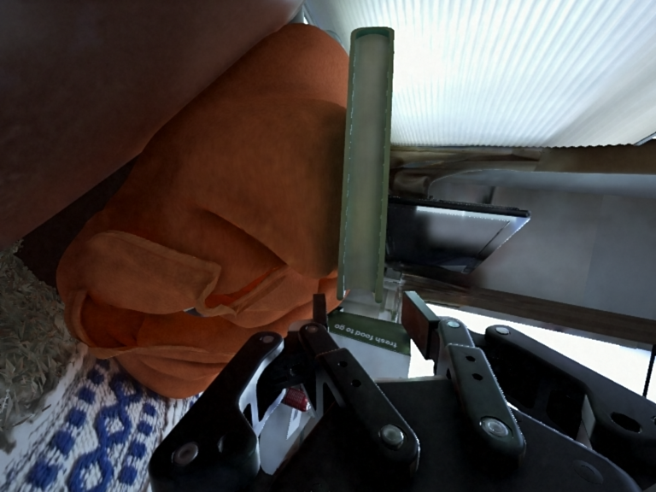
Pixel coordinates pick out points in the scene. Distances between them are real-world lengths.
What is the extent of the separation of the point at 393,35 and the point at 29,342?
34.2cm

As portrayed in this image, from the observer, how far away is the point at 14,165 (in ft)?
0.352

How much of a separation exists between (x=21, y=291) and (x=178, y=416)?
8.52 inches

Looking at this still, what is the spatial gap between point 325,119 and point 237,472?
0.191 meters

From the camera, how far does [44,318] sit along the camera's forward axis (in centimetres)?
23.1

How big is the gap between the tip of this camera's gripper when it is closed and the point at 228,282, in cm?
8.6

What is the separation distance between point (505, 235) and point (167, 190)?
1504 mm

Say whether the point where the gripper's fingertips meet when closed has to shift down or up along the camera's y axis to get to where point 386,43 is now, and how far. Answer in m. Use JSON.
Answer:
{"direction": "up", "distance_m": 0.154}

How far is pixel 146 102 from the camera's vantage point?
0.158 meters

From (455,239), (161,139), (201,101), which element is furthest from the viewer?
(455,239)

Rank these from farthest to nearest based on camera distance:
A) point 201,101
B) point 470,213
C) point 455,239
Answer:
point 455,239, point 470,213, point 201,101

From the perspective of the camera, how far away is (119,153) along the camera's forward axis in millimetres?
192

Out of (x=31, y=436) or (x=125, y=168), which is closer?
(x=31, y=436)

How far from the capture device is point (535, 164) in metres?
1.149

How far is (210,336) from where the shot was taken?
0.861ft

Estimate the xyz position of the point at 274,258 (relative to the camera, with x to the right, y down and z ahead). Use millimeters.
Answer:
(-38, 9, 188)

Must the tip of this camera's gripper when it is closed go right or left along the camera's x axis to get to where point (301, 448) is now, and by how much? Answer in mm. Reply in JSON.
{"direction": "left", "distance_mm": 28}

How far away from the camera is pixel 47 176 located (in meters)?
0.133

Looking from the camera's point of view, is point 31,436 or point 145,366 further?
point 145,366

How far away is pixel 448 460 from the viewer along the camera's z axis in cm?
6.3

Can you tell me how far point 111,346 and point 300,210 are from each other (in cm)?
24.5

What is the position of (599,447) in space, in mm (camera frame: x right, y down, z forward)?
(73, 54, 71)

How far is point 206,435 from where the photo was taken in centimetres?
6.6

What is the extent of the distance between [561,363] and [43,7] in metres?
0.195

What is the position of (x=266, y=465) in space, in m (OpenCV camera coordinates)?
(-0.244, 0.878, 1.063)

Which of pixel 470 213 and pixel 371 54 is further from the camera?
pixel 470 213

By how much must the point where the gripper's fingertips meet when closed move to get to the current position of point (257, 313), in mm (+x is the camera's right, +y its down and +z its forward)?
(-80, 19, 56)
